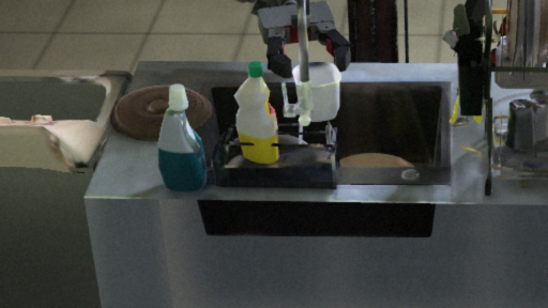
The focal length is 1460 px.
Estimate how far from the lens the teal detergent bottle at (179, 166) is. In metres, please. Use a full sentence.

Measured from the camera, the teal detergent bottle at (179, 166) is 3.27 m away.

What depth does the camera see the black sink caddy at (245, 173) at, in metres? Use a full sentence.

The z-distance from the camera to the black sink caddy at (245, 173) is 3.34 m.

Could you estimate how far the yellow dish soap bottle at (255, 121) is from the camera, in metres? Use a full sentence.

Seen from the camera, the yellow dish soap bottle at (255, 121) lies at a depth of 3.23 m.

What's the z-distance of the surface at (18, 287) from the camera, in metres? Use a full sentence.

The scene depth at the surface at (18, 287) is 3.68 m.

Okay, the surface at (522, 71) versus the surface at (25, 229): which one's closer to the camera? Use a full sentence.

Comparing how far the surface at (522, 71) and the surface at (25, 229) are from the camera, the nearer is the surface at (522, 71).

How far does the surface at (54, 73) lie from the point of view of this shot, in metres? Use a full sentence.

The surface at (54, 73) lies at roughly 3.84 m from the camera.

